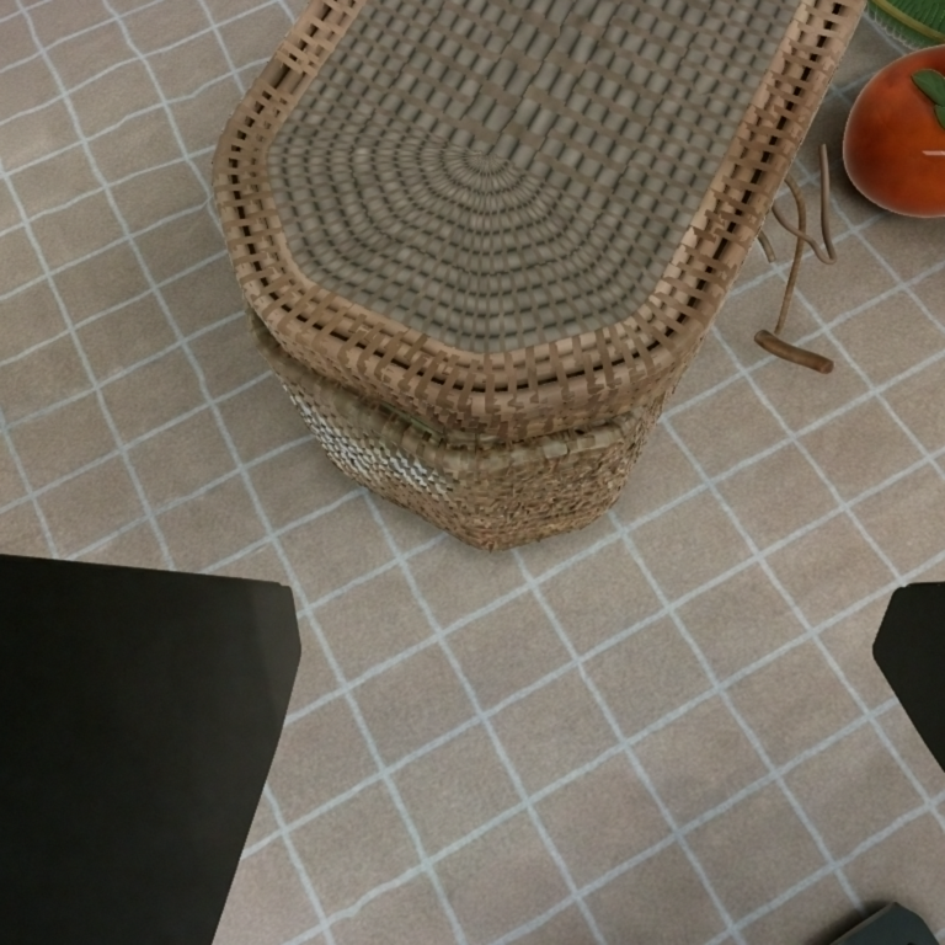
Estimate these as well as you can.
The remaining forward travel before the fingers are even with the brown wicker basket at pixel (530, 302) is 15 cm.
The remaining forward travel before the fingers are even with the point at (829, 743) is 14 cm.
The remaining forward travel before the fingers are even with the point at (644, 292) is 15 cm.
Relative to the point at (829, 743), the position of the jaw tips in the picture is higher.
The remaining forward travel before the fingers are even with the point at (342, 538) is 21 cm.
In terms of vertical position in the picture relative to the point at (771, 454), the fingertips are further down.
